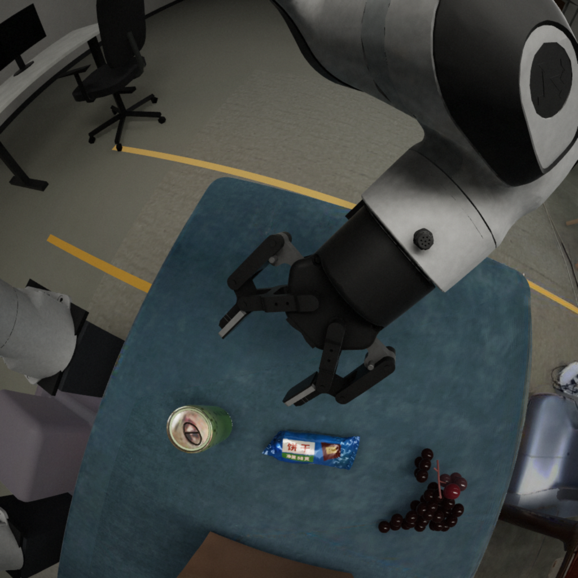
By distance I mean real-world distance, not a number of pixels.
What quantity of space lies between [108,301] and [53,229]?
2.465 ft

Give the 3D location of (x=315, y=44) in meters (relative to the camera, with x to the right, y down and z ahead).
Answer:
(0.016, -0.150, 0.139)

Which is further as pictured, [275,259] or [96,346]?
[96,346]

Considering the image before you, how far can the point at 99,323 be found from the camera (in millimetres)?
1209

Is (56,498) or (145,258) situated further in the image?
(145,258)

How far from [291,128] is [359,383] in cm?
187.5

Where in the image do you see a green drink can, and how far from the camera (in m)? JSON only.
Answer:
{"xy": [214, 423], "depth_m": 0.290}

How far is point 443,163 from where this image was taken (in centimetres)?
13.6

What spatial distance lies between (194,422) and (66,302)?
0.372 meters

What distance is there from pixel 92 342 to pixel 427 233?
0.564 meters

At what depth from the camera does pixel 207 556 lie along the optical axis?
0.248m

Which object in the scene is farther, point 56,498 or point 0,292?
point 56,498

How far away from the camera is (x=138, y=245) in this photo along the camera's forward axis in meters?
1.373

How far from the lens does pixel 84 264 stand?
1.328 meters

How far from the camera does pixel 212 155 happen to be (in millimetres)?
1623

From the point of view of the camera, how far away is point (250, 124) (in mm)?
1748

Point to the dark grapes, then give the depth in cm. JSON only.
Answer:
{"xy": [433, 497], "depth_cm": 29.9}

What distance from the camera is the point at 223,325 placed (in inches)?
9.98

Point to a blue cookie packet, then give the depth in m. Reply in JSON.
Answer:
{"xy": [310, 449], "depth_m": 0.350}

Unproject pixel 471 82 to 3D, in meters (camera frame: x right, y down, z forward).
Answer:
(0.061, -0.069, 0.069)
